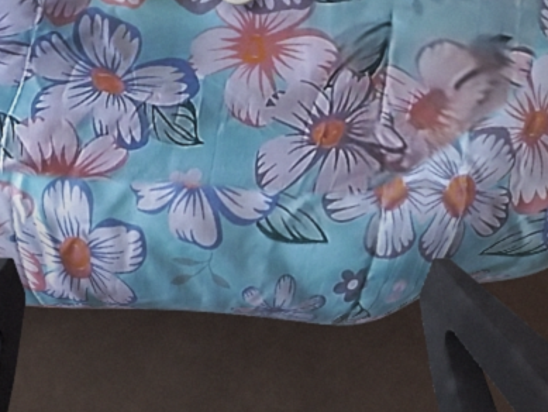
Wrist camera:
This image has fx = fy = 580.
Question: What distance separates the spot at [58, 68] from the camera?
Answer: about 10.9 inches

Question: Who's farther from the camera here, the spot at [520, 388] or the spot at [421, 257]?
Answer: the spot at [421, 257]

Question: Give the depth of the spot at [127, 268] relative to the camera.
Answer: about 11.6 inches

Question: Give me the depth of the spot at [392, 157].
Answer: about 11.6 inches

